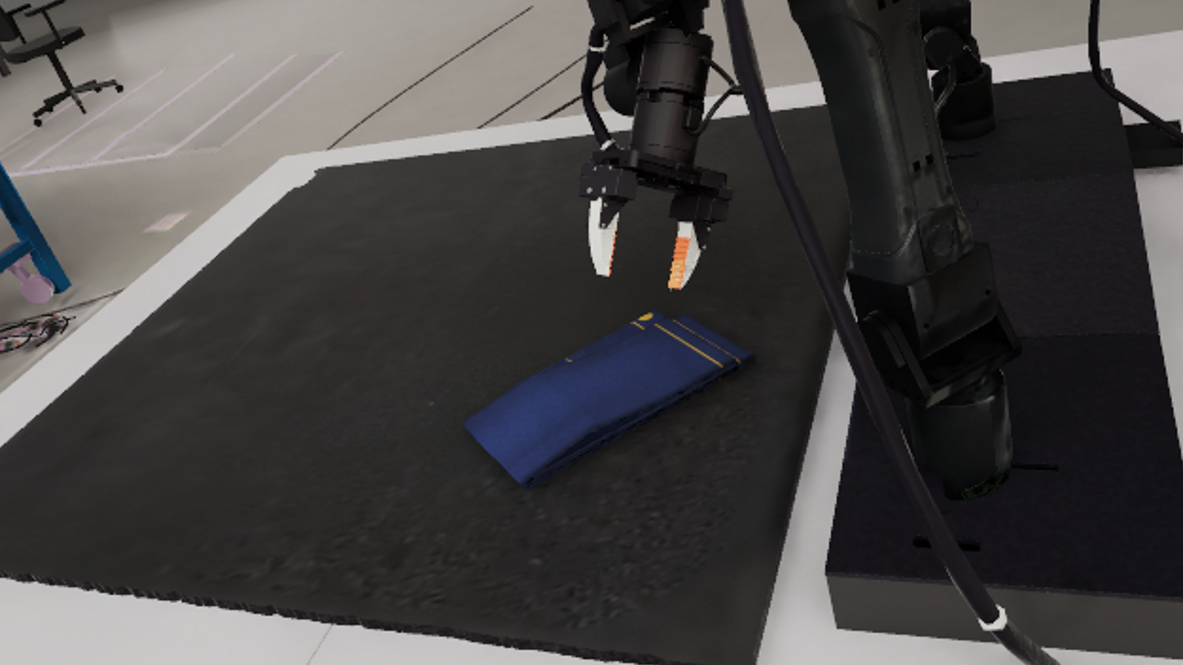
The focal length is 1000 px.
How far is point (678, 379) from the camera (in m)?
0.937
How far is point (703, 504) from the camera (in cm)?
81.5
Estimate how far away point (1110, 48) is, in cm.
132.1
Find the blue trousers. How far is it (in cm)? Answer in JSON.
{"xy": [551, 431], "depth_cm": 92.0}
